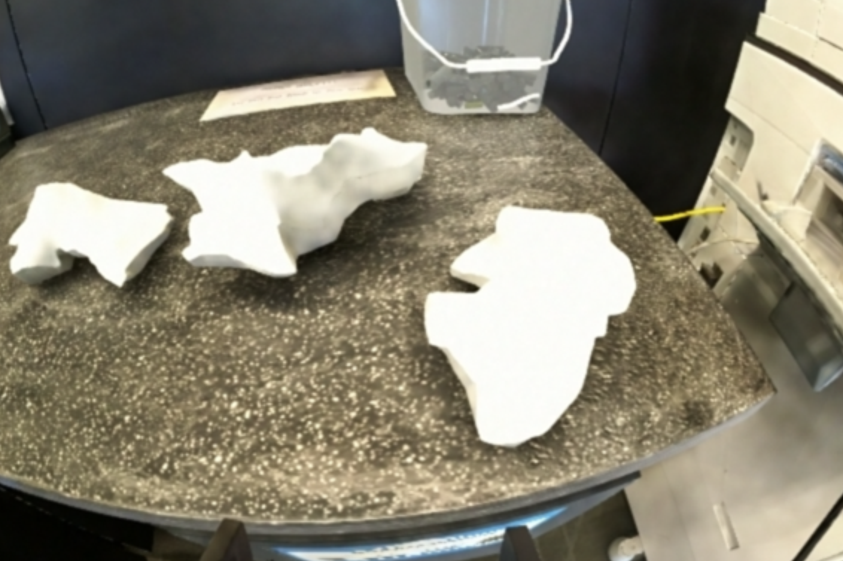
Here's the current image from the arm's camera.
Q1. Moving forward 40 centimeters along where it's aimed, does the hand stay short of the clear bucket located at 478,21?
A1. No

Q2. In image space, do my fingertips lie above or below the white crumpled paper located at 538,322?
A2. Below

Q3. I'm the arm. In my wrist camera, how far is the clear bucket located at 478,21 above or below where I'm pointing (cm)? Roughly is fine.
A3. Up by 31 centimeters

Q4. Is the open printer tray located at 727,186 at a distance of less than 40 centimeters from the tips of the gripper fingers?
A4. Yes

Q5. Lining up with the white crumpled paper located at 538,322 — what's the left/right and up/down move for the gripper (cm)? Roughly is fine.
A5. Right by 7 centimeters and up by 6 centimeters

